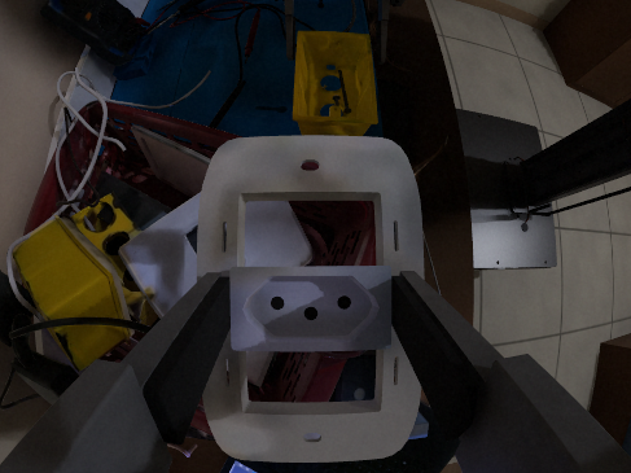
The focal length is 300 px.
Prompt: Estimate the distance from the fingertips to the yellow wall box at <359, 56>. (in m) Number only.
Response: 0.288

